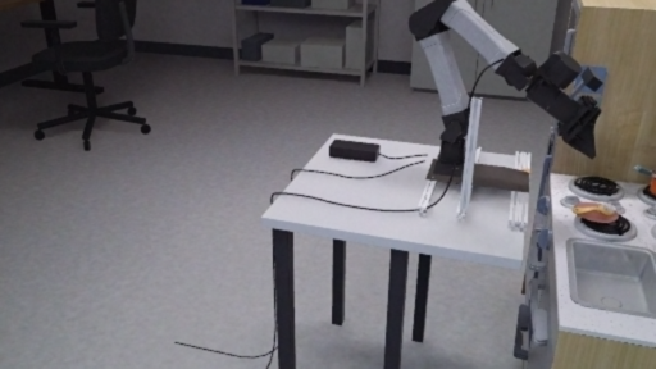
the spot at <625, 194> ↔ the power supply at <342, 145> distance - 2.4 ft
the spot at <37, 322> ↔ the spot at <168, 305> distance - 1.4 ft
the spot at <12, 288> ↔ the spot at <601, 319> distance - 6.5 ft
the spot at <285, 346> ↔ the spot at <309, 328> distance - 1.7 ft
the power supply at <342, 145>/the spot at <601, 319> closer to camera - The spot at <601, 319>
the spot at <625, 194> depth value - 5.2 ft
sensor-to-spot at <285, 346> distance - 5.0 ft
